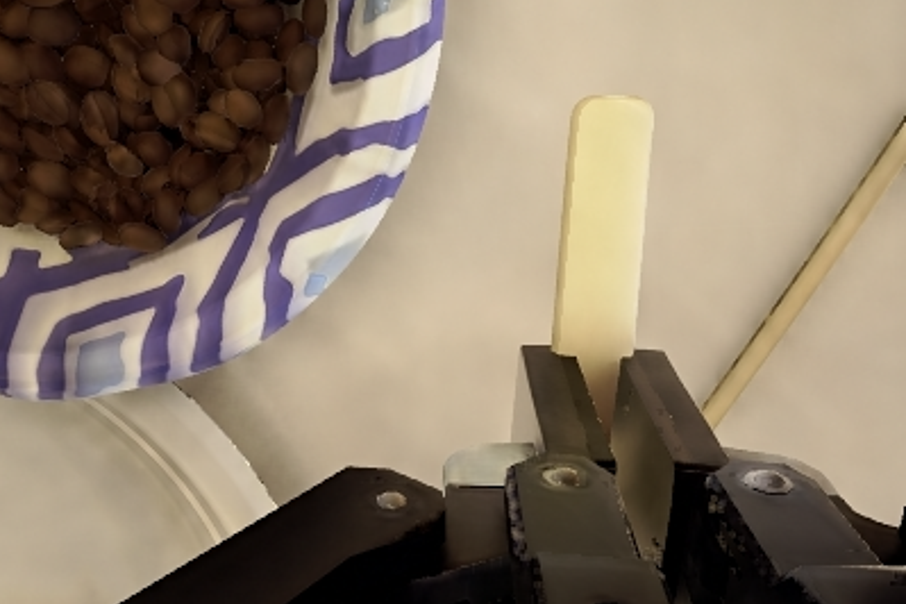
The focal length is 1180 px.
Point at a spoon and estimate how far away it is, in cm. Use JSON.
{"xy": [598, 316], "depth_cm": 15.7}
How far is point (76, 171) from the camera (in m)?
0.243
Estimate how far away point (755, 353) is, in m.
0.263
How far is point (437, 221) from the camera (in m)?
0.256
